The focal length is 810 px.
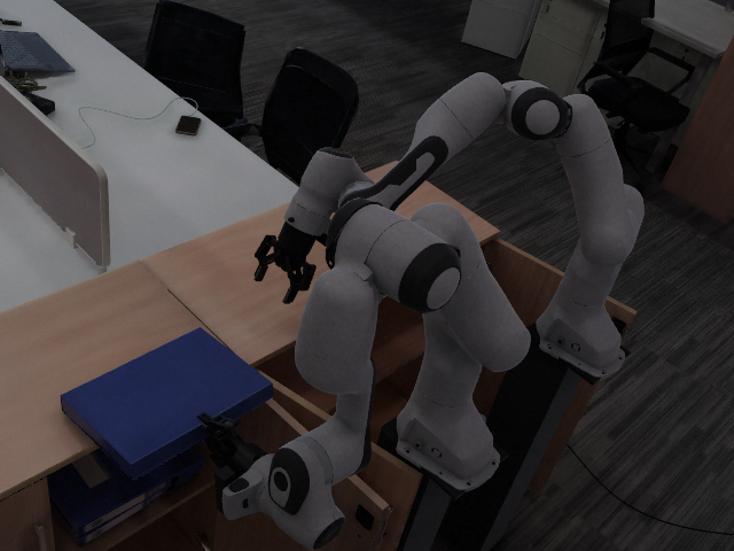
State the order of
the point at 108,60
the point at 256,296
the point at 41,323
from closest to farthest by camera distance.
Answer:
the point at 41,323 < the point at 256,296 < the point at 108,60

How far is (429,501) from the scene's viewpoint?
169.4cm

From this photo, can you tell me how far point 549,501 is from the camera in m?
2.683

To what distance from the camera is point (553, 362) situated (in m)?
1.933

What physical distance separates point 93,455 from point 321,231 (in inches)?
29.91

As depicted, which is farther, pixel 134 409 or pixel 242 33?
pixel 242 33

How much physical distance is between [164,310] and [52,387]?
0.306 m

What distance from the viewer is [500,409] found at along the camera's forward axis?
6.961 feet

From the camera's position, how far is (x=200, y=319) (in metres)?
1.790

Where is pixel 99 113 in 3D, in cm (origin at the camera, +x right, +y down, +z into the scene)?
(-87.3, -52.9, 263.9)

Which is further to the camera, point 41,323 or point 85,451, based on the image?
point 41,323

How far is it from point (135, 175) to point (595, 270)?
1376 mm

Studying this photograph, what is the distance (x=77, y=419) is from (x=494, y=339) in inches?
30.42

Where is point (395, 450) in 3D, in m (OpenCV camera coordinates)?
(0.057, 0.357, 1.650)

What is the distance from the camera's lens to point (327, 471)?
128.2 centimetres

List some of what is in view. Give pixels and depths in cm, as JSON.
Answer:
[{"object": "blue folder", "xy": [174, 385], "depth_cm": 154.7}, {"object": "chair", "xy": [321, 111], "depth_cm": 284.3}]

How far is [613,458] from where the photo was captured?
287.5cm

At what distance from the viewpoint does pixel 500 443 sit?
7.119 ft
